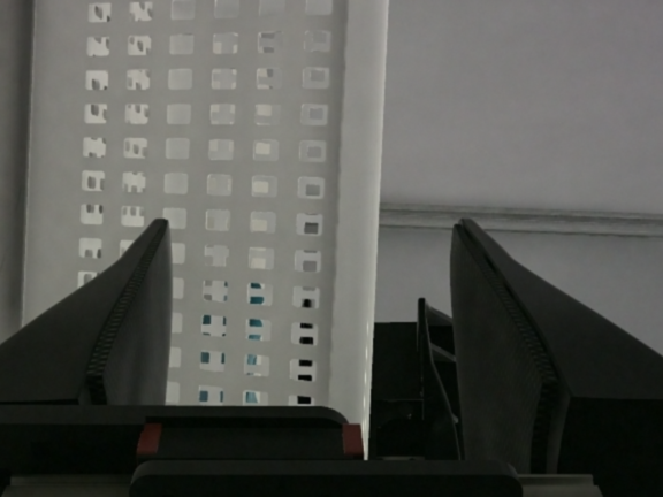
**Question:** Distance to the spot at pixel (x=460, y=52) exceeds distance to the spot at pixel (x=269, y=448) by how much?
**Answer:** by 738 millimeters

**Question:** Which one is less deep in the scene, the spot at pixel (x=477, y=84) or the spot at pixel (x=387, y=158)?
**Answer:** That's the spot at pixel (x=477, y=84).

**Question:** How far back from the lens is the spot at pixel (x=411, y=7)?
**Answer:** Maybe 804 millimeters.

**Question:** For the log: distance between the spot at pixel (x=562, y=93) and the spot at pixel (x=411, y=7)?
**Answer:** Roughly 205 millimeters in a straight line.

**Question:** Please report the distance between the lens and the spot at pixel (x=7, y=94).
**Answer:** Looks like 274 millimeters.

**Question:** Compute the depth of the spot at pixel (x=562, y=93) in camera coordinates.
**Answer:** Close to 922 millimeters.

